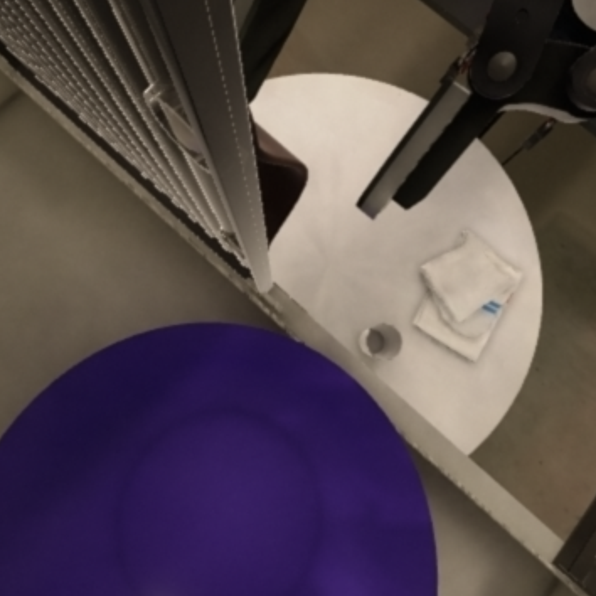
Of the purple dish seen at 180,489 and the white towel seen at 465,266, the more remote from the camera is the white towel.
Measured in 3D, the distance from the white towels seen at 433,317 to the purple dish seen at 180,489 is 64.6 centimetres.
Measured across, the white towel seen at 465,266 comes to 15.7 centimetres.
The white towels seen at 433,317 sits 76.4 centimetres from the camera.
